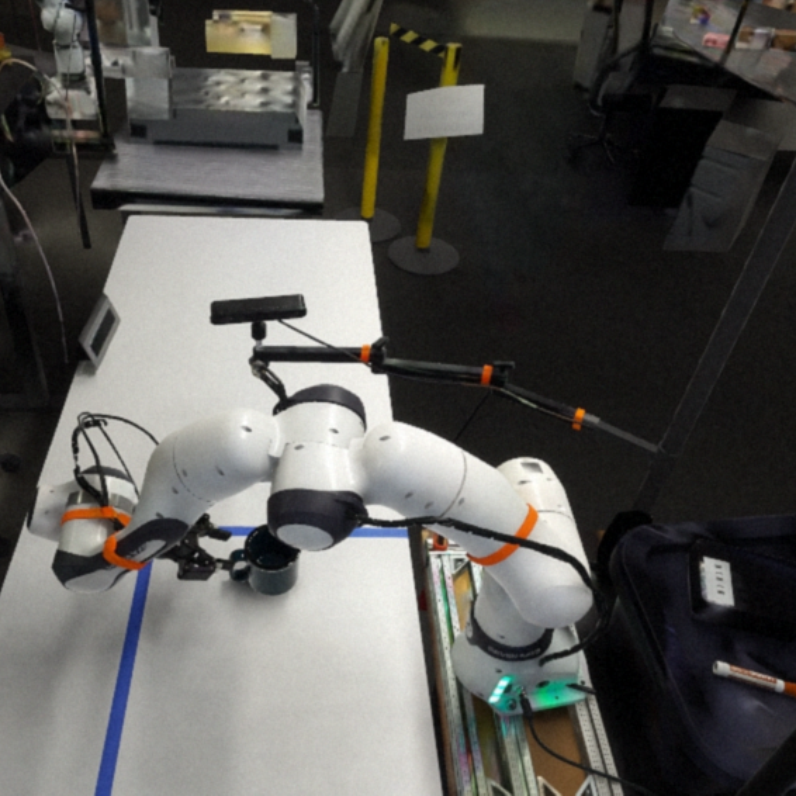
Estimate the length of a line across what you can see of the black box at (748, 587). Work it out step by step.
Actual size ≈ 12.5 cm
Edge pixels: (738, 629), (757, 552)
Size in pixels = √((757 - 738)² + (629 - 552)²) = 79 px
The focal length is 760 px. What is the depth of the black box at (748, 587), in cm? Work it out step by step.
Distance from the camera = focal length × actual size / size in pixels = 760 × 12.5 / 79 = 120.3 cm
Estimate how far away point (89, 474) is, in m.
1.118
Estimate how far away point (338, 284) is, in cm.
217.9
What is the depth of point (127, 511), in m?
1.125
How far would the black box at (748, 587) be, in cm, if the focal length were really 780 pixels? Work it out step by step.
Distance from the camera = focal length × actual size / size in pixels = 780 × 12.5 / 79 = 123.4 cm
